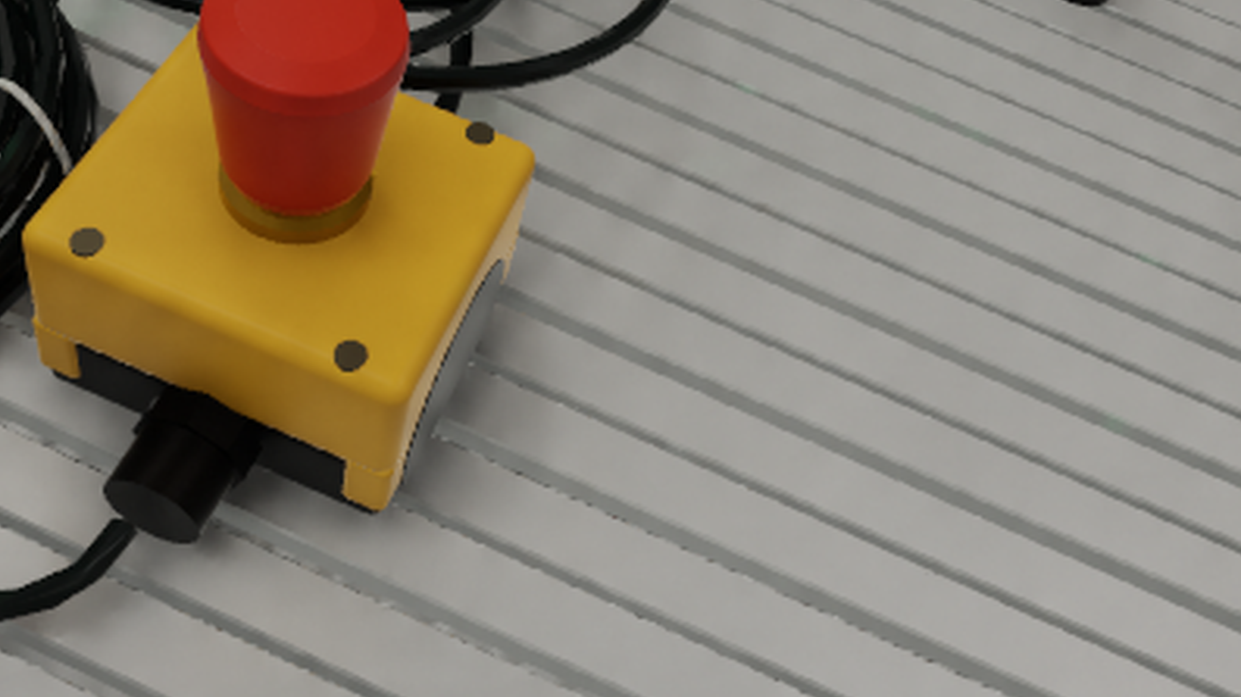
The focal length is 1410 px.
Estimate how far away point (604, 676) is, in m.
0.287
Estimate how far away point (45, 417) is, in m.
0.297
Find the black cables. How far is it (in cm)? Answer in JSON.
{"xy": [417, 79], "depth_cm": 31.7}
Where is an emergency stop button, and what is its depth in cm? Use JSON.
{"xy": [289, 173], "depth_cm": 25.2}
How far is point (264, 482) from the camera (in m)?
0.298
